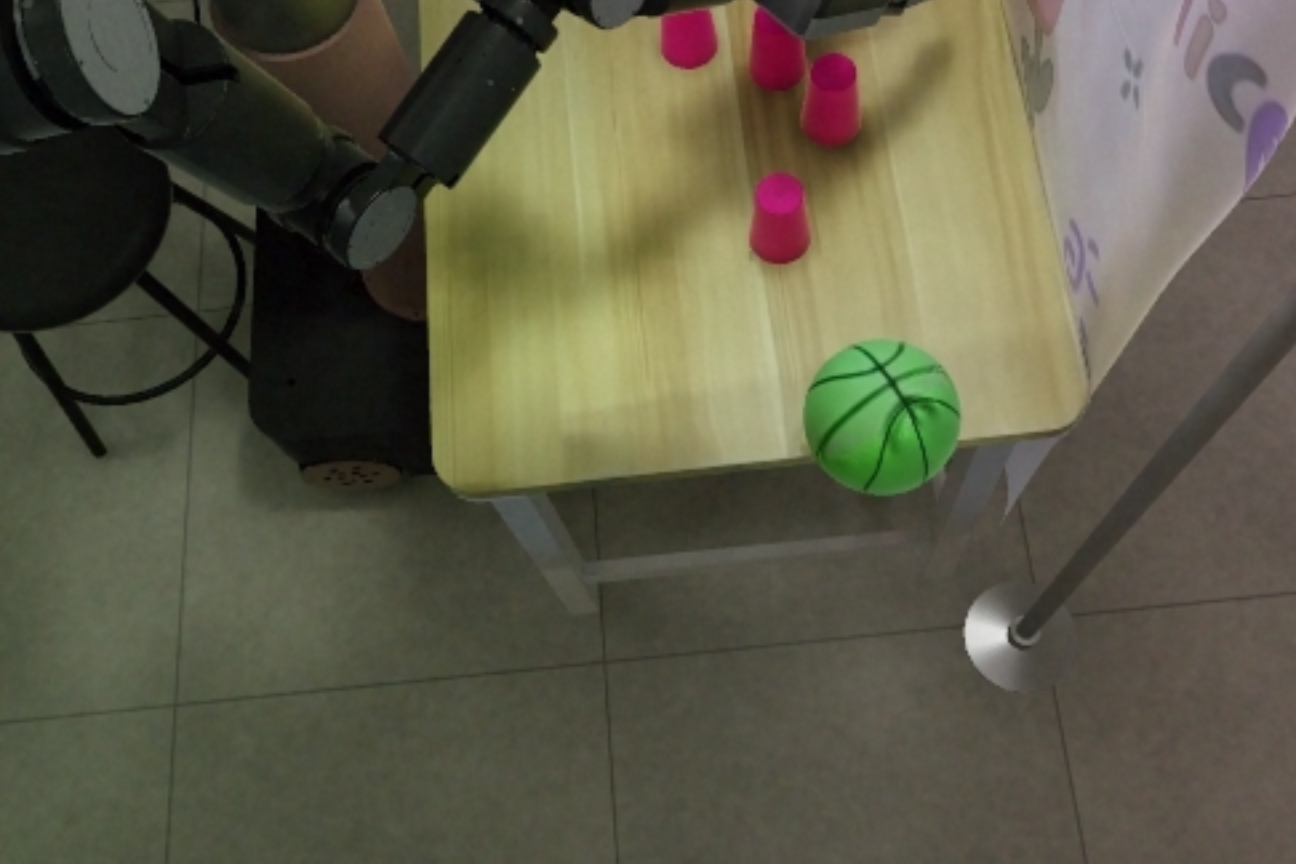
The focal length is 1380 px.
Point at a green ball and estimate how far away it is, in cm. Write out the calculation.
Pixel: (902, 398)
Edge pixels: (802, 417), (960, 417)
Apparent span = 960 - 802 = 158 px
True span ≈ 12.9 cm
Distance = focal length * true span / apparent span = 1380 * 12.9 / 158 = 112.7 cm
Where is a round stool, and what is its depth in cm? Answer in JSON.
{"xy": [30, 246], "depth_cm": 168.0}
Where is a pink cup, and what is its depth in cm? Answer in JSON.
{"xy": [830, 86], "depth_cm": 127.8}
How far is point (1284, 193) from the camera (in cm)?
211.6
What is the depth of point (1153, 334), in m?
2.04
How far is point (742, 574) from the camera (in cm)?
193.9
